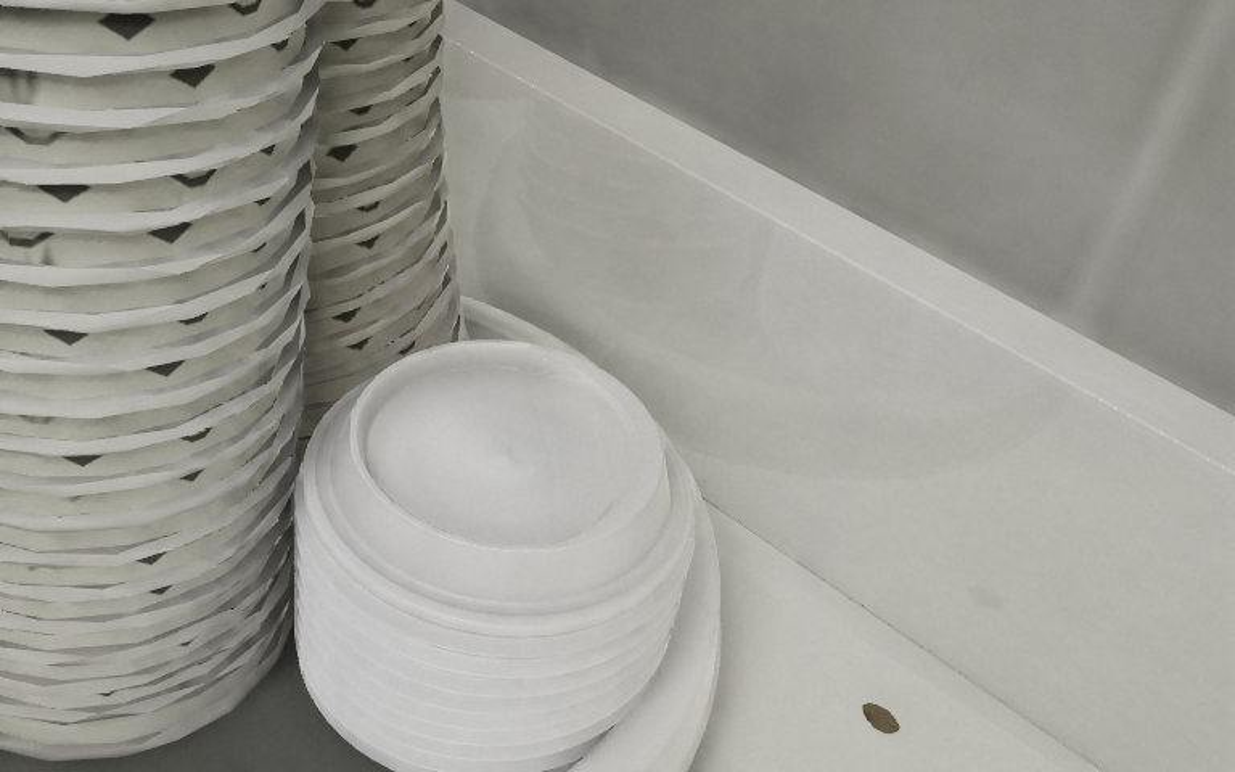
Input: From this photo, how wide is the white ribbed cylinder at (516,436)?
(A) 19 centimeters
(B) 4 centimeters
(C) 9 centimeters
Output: C
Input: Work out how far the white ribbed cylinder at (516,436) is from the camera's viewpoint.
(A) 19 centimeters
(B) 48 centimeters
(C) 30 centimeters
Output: C
